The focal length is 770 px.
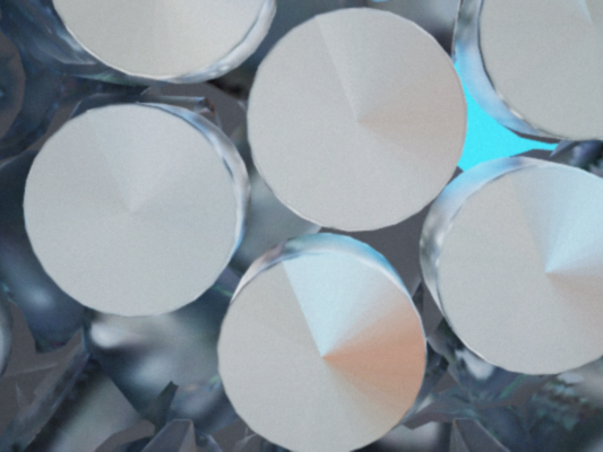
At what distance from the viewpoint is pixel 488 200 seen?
9.8 cm

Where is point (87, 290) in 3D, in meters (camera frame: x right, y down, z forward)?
(-0.028, 0.008, 0.100)

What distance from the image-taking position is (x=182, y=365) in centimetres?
12.1

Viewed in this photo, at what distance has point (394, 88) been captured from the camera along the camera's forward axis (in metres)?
0.096

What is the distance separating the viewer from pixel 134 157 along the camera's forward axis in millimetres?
98

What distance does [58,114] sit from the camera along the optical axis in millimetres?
135

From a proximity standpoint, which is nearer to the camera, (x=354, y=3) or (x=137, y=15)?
(x=137, y=15)

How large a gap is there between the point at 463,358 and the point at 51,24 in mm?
87

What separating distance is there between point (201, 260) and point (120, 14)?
32 millimetres

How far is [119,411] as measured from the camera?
0.401ft

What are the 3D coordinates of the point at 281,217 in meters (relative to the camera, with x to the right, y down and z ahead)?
(-0.003, -0.001, 0.116)

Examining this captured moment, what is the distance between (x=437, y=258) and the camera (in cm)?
10.0

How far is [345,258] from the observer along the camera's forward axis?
100mm

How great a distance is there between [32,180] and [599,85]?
72 millimetres

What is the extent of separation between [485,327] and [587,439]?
35 millimetres
